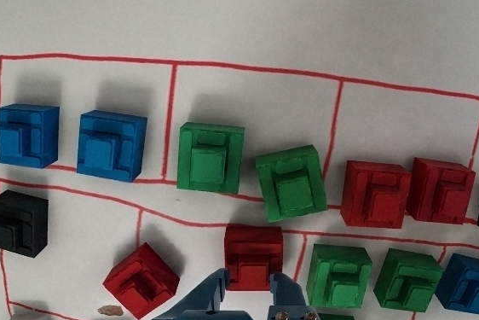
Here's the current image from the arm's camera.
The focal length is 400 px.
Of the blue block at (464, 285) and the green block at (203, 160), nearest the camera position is the green block.
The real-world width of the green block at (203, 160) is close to 32 millimeters.
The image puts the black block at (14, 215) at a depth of 203 millimeters.
